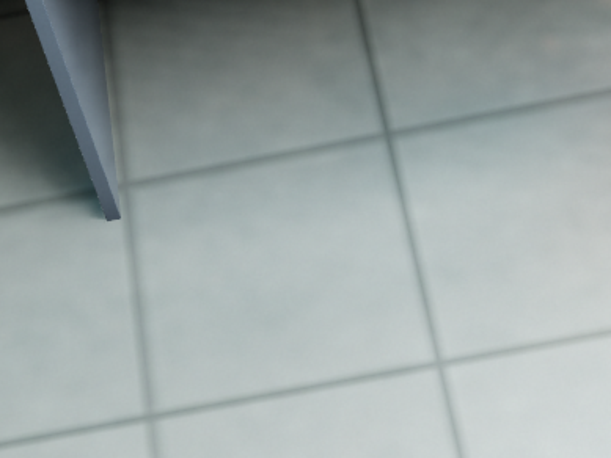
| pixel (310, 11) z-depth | 10.4 feet |
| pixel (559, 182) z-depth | 9.5 feet |
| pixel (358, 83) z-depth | 10.1 feet |
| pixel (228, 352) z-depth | 9.2 feet |
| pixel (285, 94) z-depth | 10.1 feet |
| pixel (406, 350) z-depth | 9.1 feet |
